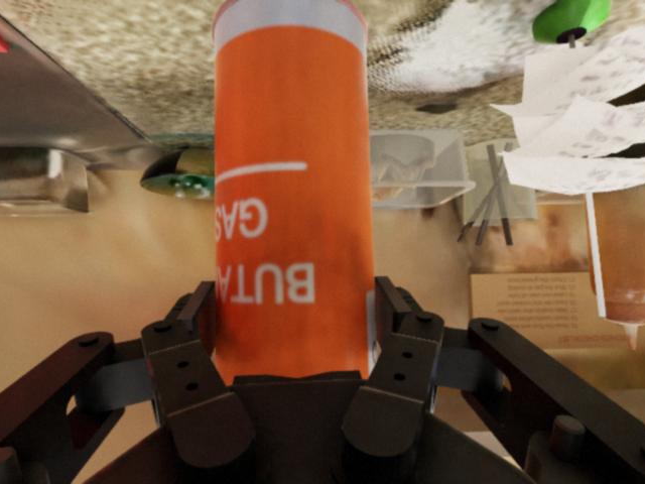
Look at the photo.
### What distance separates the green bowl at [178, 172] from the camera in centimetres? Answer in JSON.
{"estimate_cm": 40.7}

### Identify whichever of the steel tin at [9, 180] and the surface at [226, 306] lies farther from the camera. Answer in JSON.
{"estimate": "steel tin at [9, 180]"}

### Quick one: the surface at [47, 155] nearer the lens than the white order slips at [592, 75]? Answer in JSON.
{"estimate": false}

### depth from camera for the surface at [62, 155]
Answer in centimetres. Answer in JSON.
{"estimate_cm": 47.0}

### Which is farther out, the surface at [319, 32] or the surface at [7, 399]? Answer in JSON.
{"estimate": "surface at [319, 32]"}

